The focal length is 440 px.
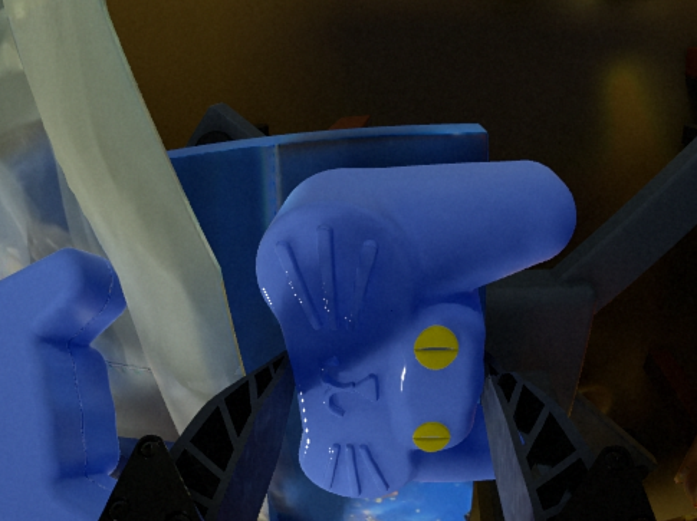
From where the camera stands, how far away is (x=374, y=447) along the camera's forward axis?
0.135m

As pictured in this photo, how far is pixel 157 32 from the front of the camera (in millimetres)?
579

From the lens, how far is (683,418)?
55.3 cm

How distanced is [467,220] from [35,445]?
17.0 centimetres

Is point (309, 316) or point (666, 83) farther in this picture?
point (666, 83)

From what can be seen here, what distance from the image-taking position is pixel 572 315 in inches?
20.58

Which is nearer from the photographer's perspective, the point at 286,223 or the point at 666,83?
the point at 286,223

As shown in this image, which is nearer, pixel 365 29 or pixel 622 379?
pixel 365 29

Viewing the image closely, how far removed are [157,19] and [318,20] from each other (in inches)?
10.22

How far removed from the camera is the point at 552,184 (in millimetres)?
102

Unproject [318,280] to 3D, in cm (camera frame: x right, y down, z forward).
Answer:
(-0.7, 0.5, 10.8)

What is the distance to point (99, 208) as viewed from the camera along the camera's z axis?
0.115 metres

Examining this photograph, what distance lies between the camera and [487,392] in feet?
0.382

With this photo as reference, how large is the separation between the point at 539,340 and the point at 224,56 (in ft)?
1.993

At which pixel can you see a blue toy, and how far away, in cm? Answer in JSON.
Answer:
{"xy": [416, 264], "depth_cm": 10.4}

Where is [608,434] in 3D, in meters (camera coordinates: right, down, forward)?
(0.463, 0.316, 0.647)

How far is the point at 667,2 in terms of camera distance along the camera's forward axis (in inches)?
17.46

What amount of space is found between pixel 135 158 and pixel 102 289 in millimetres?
79
